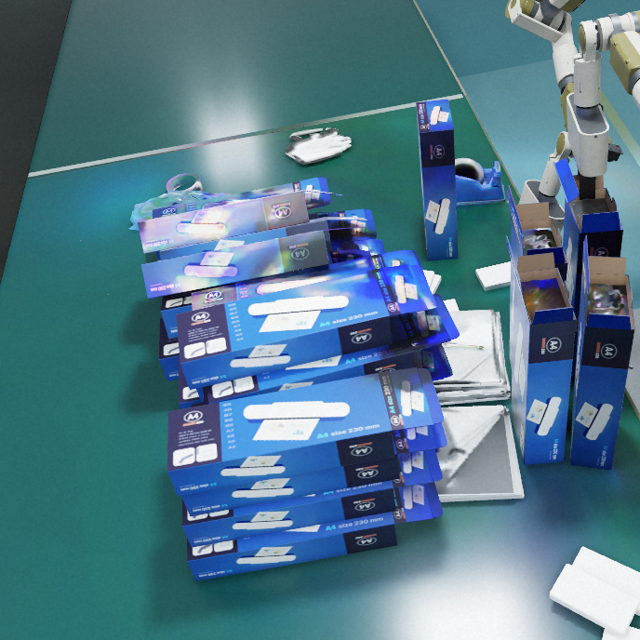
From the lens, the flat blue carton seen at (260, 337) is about 1.42 m away.
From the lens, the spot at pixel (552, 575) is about 1.41 m away.
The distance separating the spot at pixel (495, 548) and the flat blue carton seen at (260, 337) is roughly 0.54 m.
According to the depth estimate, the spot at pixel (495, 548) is 1.46 m from the camera.
